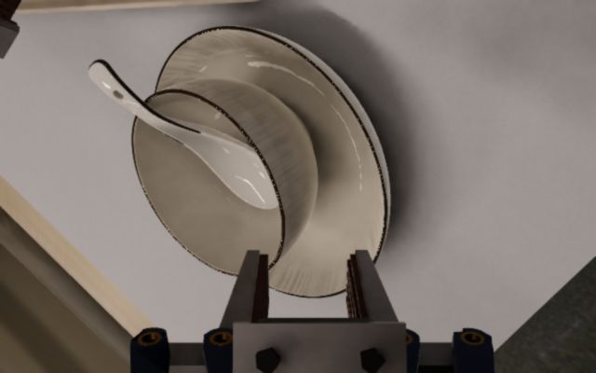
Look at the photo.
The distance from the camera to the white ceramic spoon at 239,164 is 38.6 centimetres.
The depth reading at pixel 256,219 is 39.5 centimetres.
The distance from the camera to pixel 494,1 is 28.3 centimetres.
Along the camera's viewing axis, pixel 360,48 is 33.7 centimetres out.
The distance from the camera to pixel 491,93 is 30.3 centimetres.
